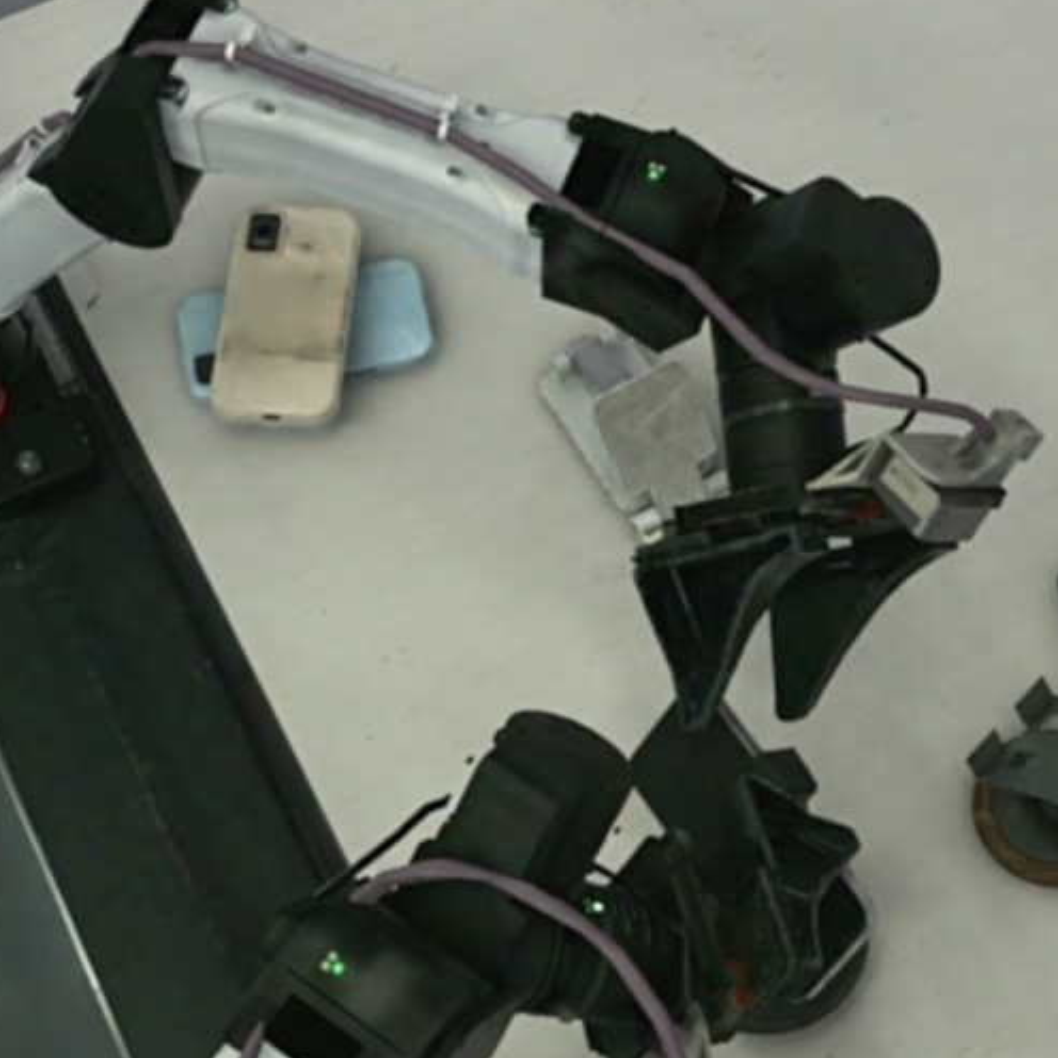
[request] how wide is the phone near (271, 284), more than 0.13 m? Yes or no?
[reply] No.
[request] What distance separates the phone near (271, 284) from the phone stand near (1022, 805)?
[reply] 0.56 m.
